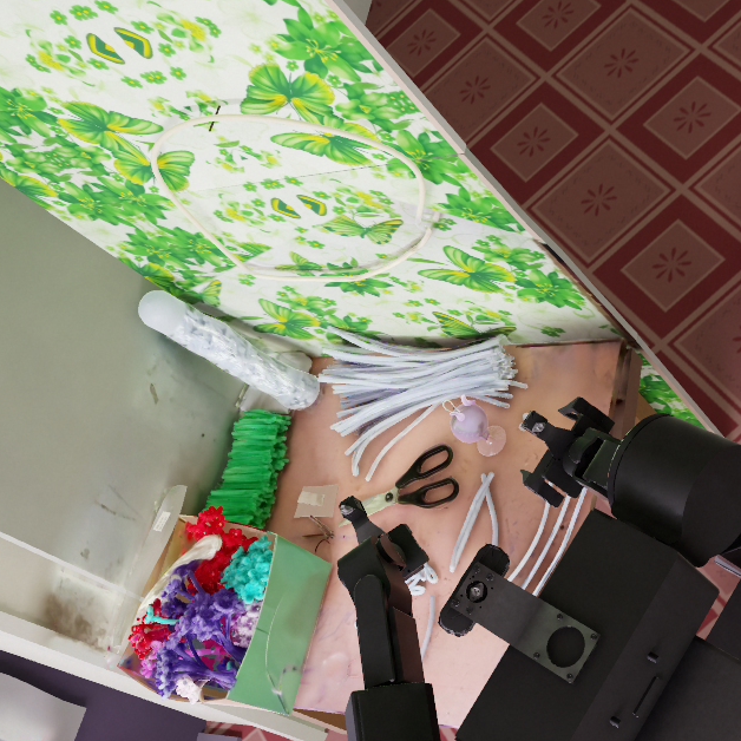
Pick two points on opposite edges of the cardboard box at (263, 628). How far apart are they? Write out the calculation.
True size ≈ 24.9 cm
Opposite edges: (252, 708), (278, 535)
Apparent size = √((278 − 252)² + (708 − 535)²) = 175 px
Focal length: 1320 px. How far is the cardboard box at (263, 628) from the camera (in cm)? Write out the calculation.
Distance = focal length × true size / apparent size = 1320 × 24.9 / 175 = 187.8 cm
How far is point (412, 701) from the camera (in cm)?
162.5
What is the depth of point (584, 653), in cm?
122.8
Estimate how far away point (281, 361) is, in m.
2.252
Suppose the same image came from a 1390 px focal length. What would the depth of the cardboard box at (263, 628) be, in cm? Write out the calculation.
Distance = focal length × true size / apparent size = 1390 × 24.9 / 175 = 197.8 cm
